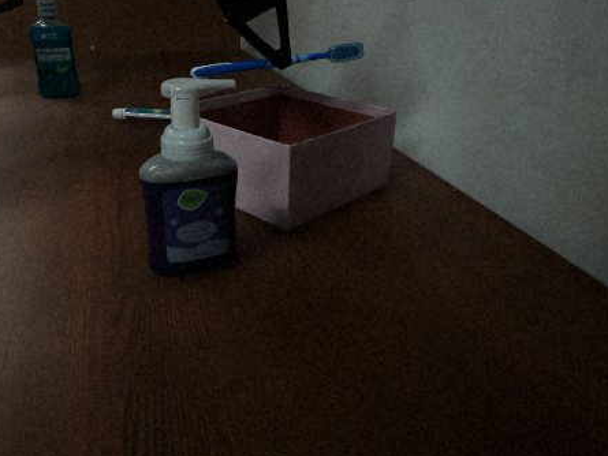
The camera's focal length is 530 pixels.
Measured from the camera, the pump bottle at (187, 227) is 0.440 metres away.
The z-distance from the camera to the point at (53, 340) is 0.379 metres.
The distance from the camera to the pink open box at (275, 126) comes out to 0.762 metres.
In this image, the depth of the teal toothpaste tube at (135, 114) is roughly 0.864 metres.
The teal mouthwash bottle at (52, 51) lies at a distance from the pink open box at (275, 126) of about 0.496 metres.
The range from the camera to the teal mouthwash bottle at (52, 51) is 0.950 metres.
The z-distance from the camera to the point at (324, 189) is 0.574 metres.
